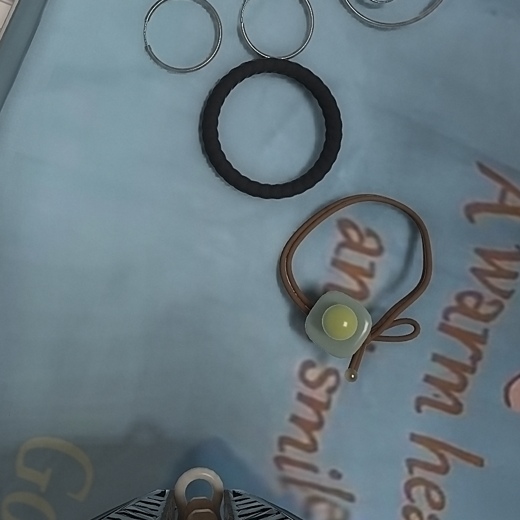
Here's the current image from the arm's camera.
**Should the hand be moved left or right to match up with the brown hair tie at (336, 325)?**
right

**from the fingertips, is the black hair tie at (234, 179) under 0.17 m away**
yep

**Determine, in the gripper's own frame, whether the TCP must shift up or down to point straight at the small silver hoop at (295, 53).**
up

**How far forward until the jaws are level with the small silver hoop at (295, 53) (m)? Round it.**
0.06

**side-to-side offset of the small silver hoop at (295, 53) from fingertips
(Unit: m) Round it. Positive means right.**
+0.04

